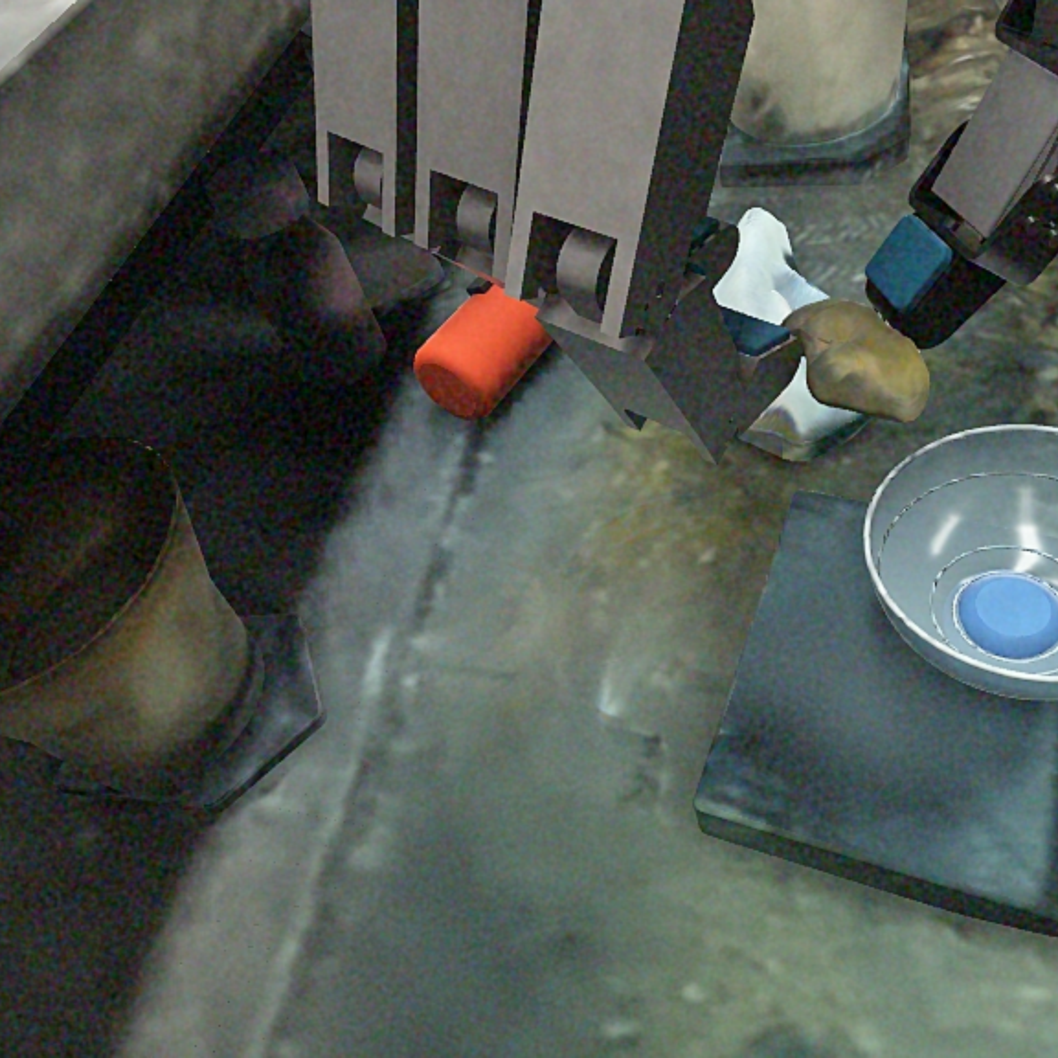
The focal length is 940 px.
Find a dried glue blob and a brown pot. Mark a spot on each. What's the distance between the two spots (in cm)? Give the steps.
Dried glue blob: pixel (886, 368), depth ≈ 22.9 cm
Brown pot: pixel (59, 605), depth ≈ 30.3 cm
Offset in the image plane ≈ 25.2 cm
Depth offset = 30.3 - 22.9 = 7.4 cm
Total distance = sqrt(offset in the image plane^2 + depth offset^2) = sqrt(25.2^2 + 7.4^2) = 26.3 cm
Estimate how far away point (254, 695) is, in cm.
30.7
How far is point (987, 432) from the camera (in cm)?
24.5
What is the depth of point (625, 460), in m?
0.356
